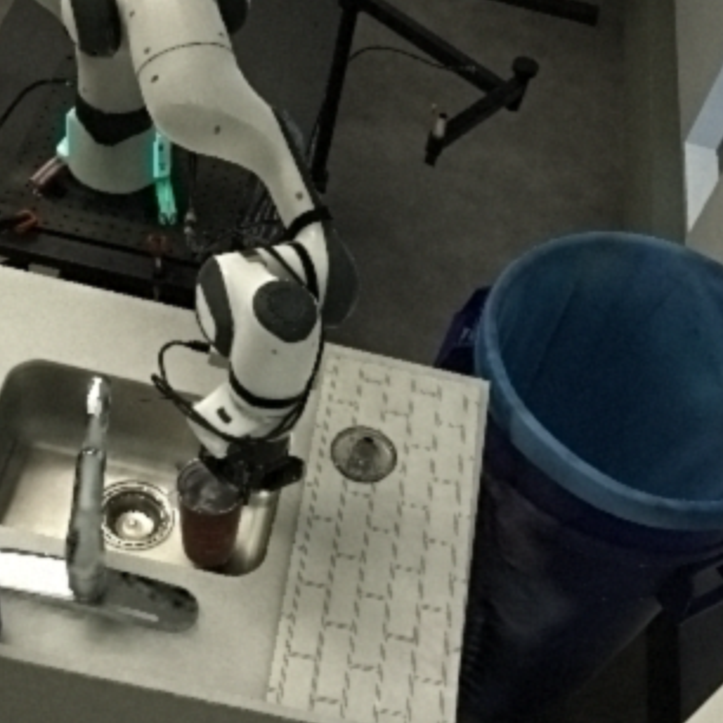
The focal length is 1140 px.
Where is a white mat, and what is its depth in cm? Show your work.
Pixel: (362, 620)
Edge pixels: (295, 531), (467, 562)
Span in the image = √((467 − 295)² + (562 − 531)²) = 175 px
Physical span ≈ 22.0 cm
Distance from the camera = focal length × physical span ÷ span in the image = 1140 × 22.0 ÷ 175 = 143.3 cm
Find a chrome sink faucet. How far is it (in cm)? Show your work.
Pixel: (88, 494)
Edge pixels: (85, 447), (85, 578)
Span in the image = 578 − 447 = 131 px
Physical span ≈ 14.4 cm
Distance from the camera = focal length × physical span ÷ span in the image = 1140 × 14.4 ÷ 131 = 125.3 cm
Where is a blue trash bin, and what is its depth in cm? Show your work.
Pixel: (665, 355)
Edge pixels: (622, 231), (649, 618)
Span in the image = √((649 − 622)² + (618 − 231)²) = 388 px
Physical span ≈ 65.2 cm
Distance from the camera = focal length × physical span ÷ span in the image = 1140 × 65.2 ÷ 388 = 191.6 cm
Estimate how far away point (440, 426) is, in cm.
155.3
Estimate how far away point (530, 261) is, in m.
1.834
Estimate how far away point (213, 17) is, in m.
1.227
